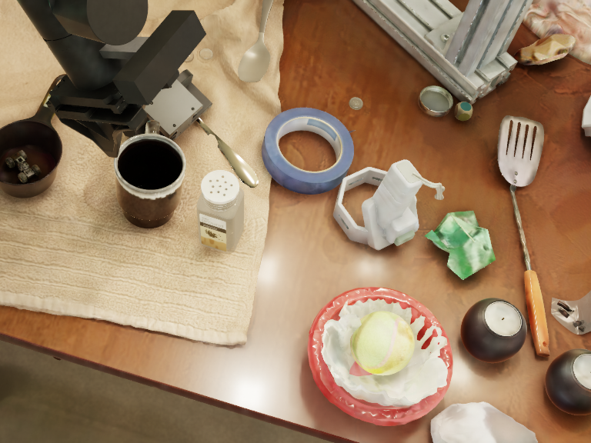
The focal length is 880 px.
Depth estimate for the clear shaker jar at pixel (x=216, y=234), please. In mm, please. Approx. 931 mm.
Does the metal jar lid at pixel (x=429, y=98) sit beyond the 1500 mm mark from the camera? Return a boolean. False
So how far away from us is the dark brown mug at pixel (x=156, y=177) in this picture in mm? Approx. 977 mm.
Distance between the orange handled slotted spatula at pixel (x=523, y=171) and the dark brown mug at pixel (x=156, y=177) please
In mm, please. Approx. 448 mm.
